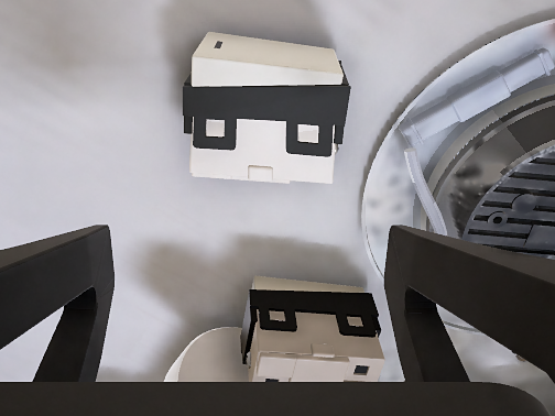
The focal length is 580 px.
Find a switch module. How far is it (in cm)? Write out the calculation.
Location: (249, 121)
Edges: (182, 101), (345, 124)
Size in pixels = √((345 - 182)² + (124 - 101)²) = 165 px
Actual size ≈ 4.2 cm
Depth = focal length × actual size / size in pixels = 580 × 4.2 / 165 = 14.8 cm
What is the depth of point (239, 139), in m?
0.152
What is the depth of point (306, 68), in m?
0.141
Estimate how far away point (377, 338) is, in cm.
18.7
